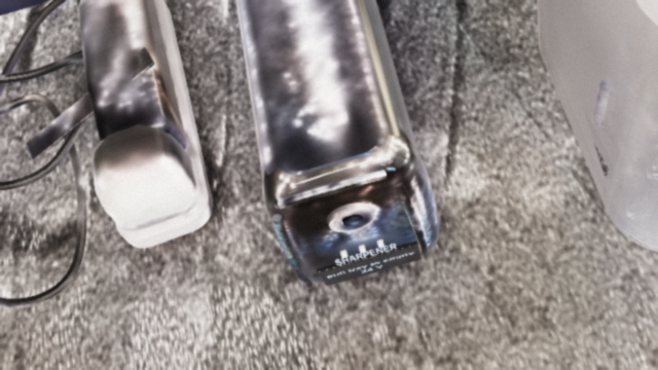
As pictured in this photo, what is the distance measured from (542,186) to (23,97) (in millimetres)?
322

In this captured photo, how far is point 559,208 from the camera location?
1.403ft

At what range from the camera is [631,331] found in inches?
15.50

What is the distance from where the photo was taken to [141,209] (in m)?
0.419

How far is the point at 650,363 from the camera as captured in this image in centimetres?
38.6

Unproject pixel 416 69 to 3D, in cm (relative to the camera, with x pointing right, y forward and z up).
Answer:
(5.2, 48.1, 6.8)

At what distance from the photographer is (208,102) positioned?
19.58 inches

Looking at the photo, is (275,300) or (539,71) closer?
(275,300)

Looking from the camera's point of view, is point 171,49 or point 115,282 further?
point 171,49

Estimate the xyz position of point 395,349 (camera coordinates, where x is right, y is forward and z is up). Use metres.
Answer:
(0.033, 0.410, -0.083)

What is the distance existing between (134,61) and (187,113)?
1.96 inches

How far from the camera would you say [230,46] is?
1.684ft

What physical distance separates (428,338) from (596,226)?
0.104 meters

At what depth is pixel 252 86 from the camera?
378 millimetres

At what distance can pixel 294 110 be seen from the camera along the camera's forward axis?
36.2 centimetres

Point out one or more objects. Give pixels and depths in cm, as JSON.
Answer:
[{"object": "small black white appliance", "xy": [130, 158], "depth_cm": 41.2}, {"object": "black electric pencil sharpener", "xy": [313, 53], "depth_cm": 37.5}]

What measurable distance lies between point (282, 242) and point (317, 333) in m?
0.075
